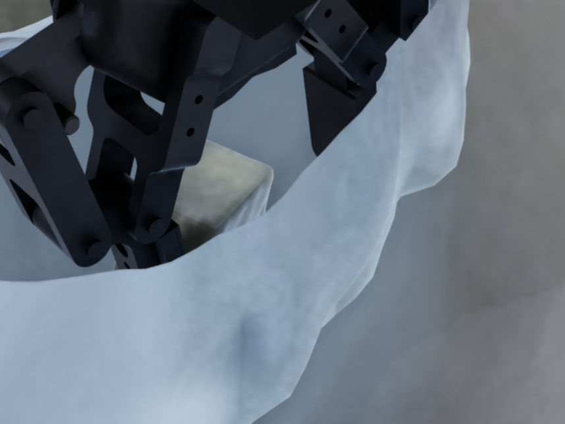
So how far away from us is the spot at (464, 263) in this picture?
approximately 0.393m
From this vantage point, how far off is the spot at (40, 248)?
approximately 0.390m
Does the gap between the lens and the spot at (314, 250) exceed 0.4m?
no
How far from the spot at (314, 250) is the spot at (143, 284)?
approximately 0.046m
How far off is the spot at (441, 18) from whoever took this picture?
approximately 0.309m
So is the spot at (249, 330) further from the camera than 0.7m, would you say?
no
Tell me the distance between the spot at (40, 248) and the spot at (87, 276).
approximately 0.125m
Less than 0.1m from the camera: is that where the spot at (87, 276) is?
no
